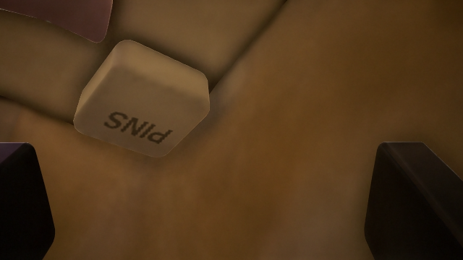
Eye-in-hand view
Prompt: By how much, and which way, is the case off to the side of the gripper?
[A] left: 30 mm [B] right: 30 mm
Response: A

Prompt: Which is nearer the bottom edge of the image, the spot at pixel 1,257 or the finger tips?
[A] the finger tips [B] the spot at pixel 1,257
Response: B

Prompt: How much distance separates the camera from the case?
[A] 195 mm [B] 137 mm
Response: B

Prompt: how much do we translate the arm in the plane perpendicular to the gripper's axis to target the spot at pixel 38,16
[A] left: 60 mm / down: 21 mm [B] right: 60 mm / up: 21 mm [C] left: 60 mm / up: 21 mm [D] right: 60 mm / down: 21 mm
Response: C

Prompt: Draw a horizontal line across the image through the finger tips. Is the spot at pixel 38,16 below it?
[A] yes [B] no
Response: B

